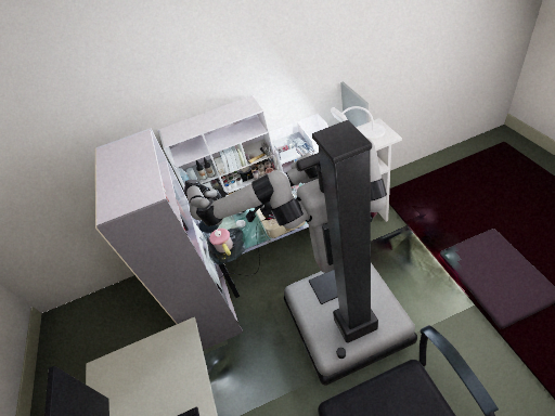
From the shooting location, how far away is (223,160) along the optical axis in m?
1.824

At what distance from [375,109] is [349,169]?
4.579 feet

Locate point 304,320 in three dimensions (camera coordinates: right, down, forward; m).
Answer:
(0.124, 0.523, 1.724)

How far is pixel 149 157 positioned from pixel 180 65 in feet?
1.594

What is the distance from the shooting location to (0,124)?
5.031 ft

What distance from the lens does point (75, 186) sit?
1.831 m

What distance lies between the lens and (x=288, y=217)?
3.906 ft

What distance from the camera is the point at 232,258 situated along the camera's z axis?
5.906ft

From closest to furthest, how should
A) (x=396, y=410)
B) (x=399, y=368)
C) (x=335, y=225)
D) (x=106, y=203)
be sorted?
(x=335, y=225) → (x=106, y=203) → (x=396, y=410) → (x=399, y=368)

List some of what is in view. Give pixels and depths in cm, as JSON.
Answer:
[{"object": "office chair", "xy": [408, 392], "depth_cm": 151.8}]

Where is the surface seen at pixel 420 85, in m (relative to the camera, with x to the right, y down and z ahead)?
(0.840, -0.725, 2.178)

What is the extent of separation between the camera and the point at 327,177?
99.6 cm

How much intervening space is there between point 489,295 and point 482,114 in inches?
53.51

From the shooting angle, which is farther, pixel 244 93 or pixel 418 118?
pixel 418 118

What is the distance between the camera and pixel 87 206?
75.79 inches

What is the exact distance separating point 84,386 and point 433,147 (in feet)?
7.934

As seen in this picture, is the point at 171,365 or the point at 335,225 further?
the point at 171,365

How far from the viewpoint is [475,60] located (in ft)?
7.228
